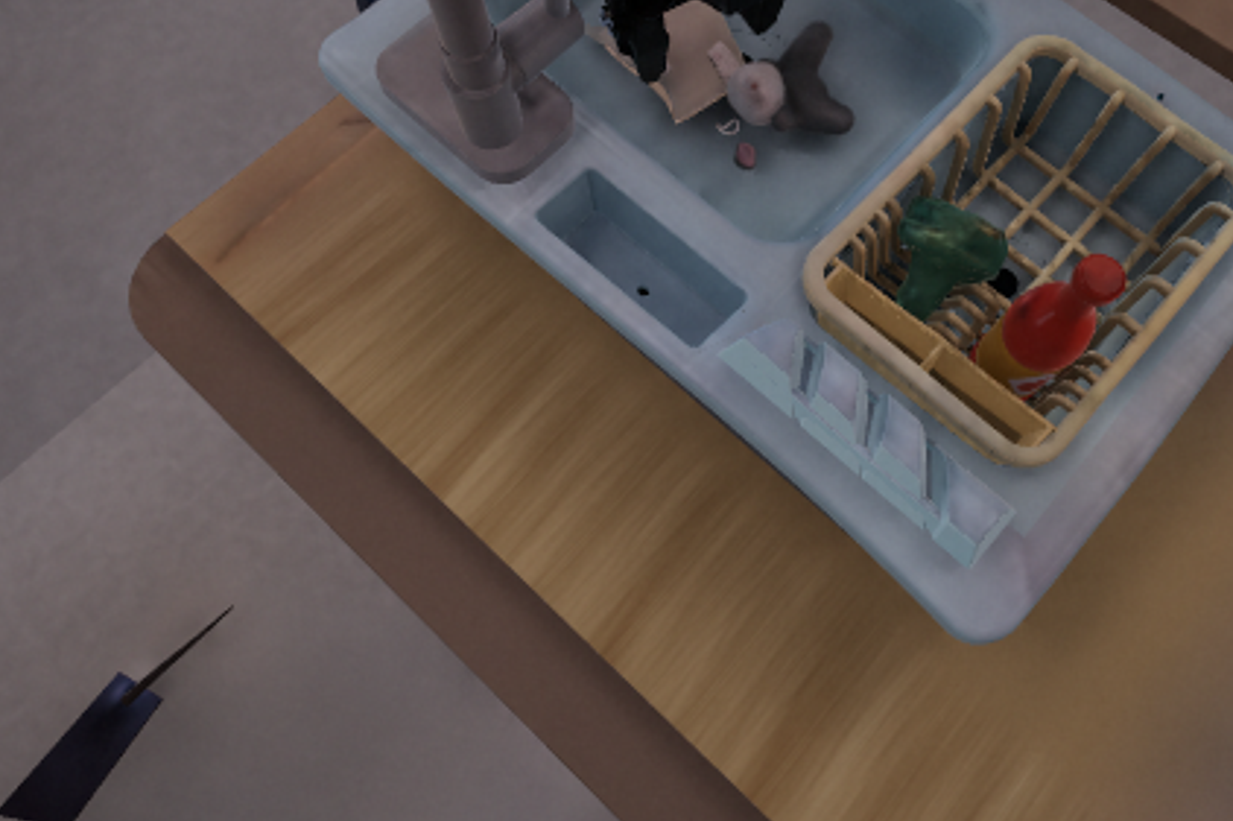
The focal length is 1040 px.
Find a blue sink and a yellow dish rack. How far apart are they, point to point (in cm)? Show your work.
Blue sink: at (708, 229), depth ≈ 45.3 cm
Yellow dish rack: at (854, 305), depth ≈ 47.7 cm
Difference in the image plane ≈ 7.4 cm
Depth difference = 47.7 - 45.3 = 2.4 cm
Straight-line distance = √(difference in the image plane² + depth difference²) = √(7.4² + 2.4²) = 7.8 cm
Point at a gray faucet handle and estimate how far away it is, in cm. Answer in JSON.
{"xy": [527, 39], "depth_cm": 42.4}
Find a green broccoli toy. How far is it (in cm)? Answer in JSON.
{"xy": [933, 267], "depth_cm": 45.3}
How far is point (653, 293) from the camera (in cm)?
48.2
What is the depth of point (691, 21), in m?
0.536
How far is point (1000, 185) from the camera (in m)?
0.520
